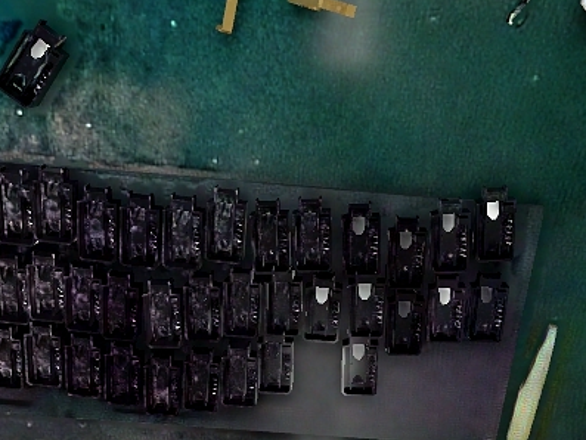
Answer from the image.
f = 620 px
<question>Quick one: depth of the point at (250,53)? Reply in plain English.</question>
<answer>Measured from the camera, the point at (250,53) is 10.9 inches away.</answer>
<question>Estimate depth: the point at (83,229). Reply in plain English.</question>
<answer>In camera coordinates, the point at (83,229) has a depth of 11.6 inches.</answer>
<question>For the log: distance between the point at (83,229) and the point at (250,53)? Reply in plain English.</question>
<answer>The point at (83,229) and the point at (250,53) sit about 4.4 inches from each other.</answer>
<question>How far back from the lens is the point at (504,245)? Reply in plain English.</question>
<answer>Seen from the camera, the point at (504,245) lies at a depth of 11.3 inches.</answer>
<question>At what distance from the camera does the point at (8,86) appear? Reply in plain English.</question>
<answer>The picture puts the point at (8,86) at a depth of 11.2 inches.</answer>
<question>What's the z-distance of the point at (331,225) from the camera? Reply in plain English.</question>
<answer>The camera sees the point at (331,225) at a depth of 11.4 inches.</answer>
